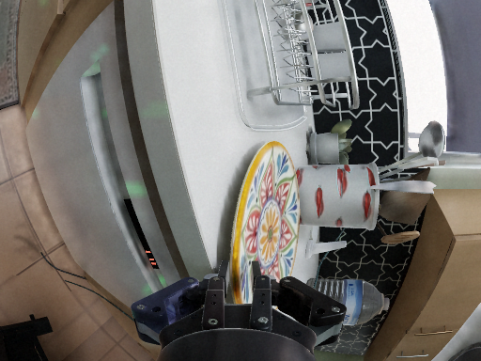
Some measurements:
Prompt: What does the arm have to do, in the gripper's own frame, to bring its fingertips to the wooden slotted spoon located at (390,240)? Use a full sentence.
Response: The TCP reaches the wooden slotted spoon located at (390,240) after a tool-frame translation of 29.4 cm to the right, 3.5 cm down and 14.0 cm forward.

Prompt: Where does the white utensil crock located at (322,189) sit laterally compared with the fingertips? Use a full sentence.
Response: Lining my fingers up with the white utensil crock located at (322,189) takes a sideways move of 15.7 cm to the right.

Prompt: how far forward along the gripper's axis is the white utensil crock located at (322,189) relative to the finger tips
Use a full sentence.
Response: Ignoring sideways offset, the white utensil crock located at (322,189) is ahead of the fingertips along the approach axis by 19.6 cm.

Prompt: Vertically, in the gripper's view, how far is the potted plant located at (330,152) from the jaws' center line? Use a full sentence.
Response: Measured in the wrist cam image, the potted plant located at (330,152)'s vertical distance from the end effector's aim line is 15.0 cm up.

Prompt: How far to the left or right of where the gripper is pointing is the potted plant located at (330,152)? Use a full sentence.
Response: Laterally, the potted plant located at (330,152) lies away from the gripper tips by 24.1 cm to the right.

